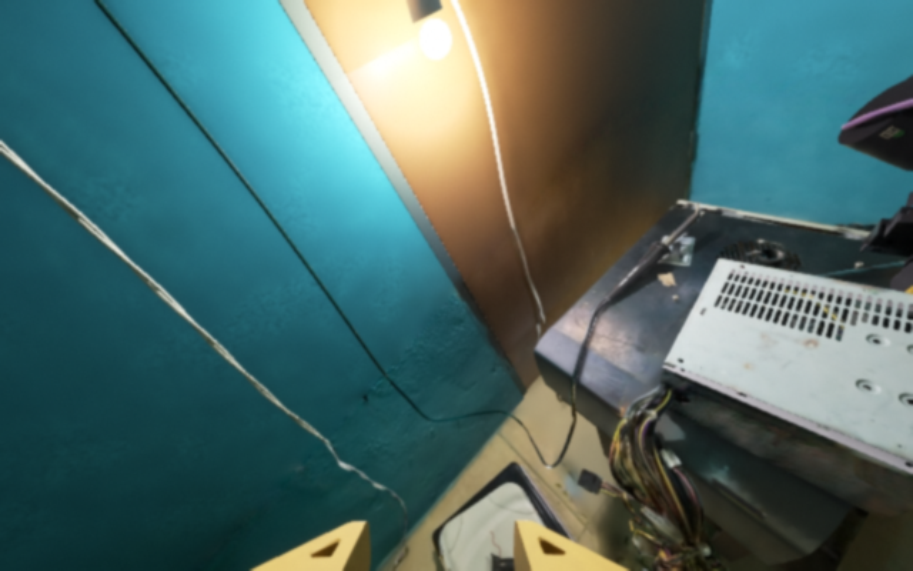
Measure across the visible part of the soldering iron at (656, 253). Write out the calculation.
True size: about 17.7 cm
Opposite edges: (609, 301), (697, 213)
Size in pixels = sqrt((697 - 609)^2 + (301 - 213)^2) = 124 px
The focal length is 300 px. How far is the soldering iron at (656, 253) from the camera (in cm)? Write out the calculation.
Distance = focal length * true size / size in pixels = 300 * 17.7 / 124 = 42.8 cm
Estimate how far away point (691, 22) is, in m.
0.662
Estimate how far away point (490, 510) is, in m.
0.627
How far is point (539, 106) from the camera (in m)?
0.503
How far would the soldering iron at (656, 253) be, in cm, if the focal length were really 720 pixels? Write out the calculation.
Distance = focal length * true size / size in pixels = 720 * 17.7 / 124 = 102.8 cm
